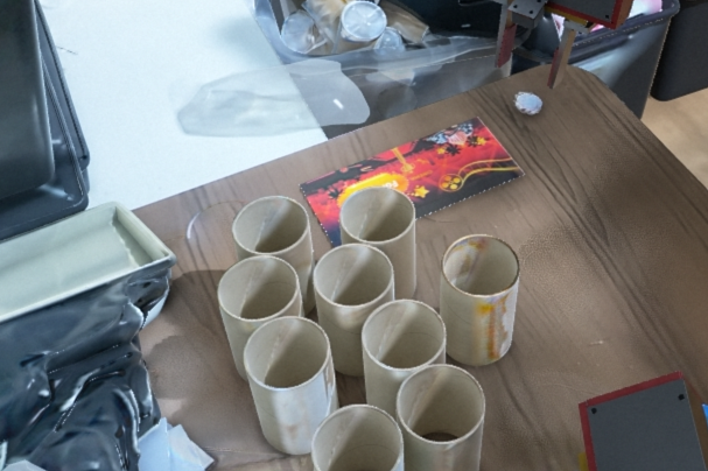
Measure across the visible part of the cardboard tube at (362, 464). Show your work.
True span ≈ 5.9 cm
Edges: (312, 464), (403, 464)
Span in the image = 403 - 312 = 91 px
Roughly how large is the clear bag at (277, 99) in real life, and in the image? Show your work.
True span ≈ 20.0 cm
Edges: (178, 115), (358, 87)
Span in the image = sqrt((358 - 178)^2 + (115 - 87)^2) = 182 px
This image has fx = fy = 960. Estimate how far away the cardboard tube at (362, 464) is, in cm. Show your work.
Distance = focal length * true span / span in the image = 960 * 5.9 / 91 = 62.2 cm
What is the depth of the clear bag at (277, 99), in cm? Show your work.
Distance = focal length * true span / span in the image = 960 * 20.0 / 182 = 105.5 cm
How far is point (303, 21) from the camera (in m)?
1.301
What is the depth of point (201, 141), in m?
1.036
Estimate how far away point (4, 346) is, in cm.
72.9
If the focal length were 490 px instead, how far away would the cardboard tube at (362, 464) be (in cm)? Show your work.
Distance = focal length * true span / span in the image = 490 * 5.9 / 91 = 31.8 cm
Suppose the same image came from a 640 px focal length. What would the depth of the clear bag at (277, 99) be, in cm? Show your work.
Distance = focal length * true span / span in the image = 640 * 20.0 / 182 = 70.3 cm
